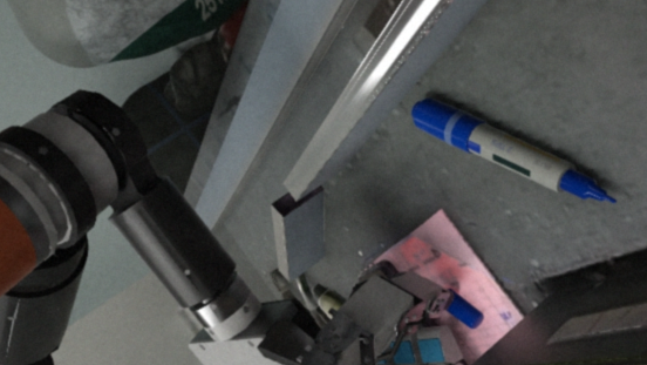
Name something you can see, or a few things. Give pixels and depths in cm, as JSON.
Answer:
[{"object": "small grey offcut", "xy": [297, 236], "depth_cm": 66.7}, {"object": "blue marker cap", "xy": [460, 303], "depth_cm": 52.8}, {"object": "long grey strip", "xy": [292, 69], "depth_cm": 51.6}]

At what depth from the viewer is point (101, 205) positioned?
0.411 m

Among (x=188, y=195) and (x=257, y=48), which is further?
(x=188, y=195)

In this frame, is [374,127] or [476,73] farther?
[374,127]

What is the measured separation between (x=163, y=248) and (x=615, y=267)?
26.6 centimetres

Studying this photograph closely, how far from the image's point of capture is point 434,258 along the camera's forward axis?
21.22 inches

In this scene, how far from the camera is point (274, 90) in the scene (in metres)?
0.562

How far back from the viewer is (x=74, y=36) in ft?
6.263

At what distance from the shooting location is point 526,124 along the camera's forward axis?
0.374 meters

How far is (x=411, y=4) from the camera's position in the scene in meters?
0.315

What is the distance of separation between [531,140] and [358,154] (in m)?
0.193

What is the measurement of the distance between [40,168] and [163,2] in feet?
5.609

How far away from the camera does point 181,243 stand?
1.433 ft

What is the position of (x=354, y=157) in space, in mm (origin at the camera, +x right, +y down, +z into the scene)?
(25, -20, 559)

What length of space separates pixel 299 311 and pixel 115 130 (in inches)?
6.42

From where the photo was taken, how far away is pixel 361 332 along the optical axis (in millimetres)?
421

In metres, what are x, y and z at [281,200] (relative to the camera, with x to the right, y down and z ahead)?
(-0.038, 0.016, 0.639)

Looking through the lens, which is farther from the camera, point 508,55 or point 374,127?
point 374,127
